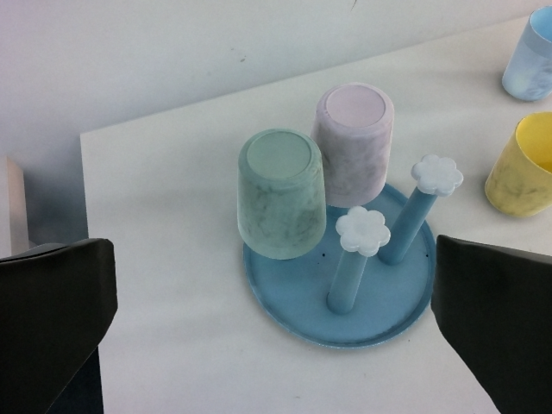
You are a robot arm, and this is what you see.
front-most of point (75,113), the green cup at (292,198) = The green cup at (292,198)
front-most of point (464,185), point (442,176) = Point (442,176)
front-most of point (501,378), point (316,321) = Point (501,378)
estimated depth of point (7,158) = 44.1 centimetres
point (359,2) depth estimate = 42.7 centimetres
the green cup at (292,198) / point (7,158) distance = 39.4 centimetres
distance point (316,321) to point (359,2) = 36.0 centimetres
